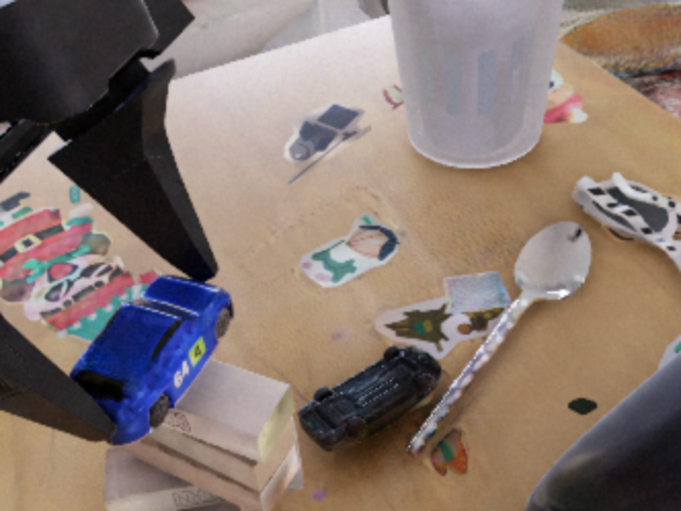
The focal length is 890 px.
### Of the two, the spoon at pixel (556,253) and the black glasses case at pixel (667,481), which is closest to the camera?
the black glasses case

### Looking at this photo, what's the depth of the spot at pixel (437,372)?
42.4 centimetres

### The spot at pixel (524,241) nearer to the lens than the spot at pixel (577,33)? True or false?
true

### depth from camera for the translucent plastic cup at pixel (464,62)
50.4 centimetres

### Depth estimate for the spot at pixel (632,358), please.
44.1 centimetres

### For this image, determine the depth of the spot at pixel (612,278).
48.2 centimetres

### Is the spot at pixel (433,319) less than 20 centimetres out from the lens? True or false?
false

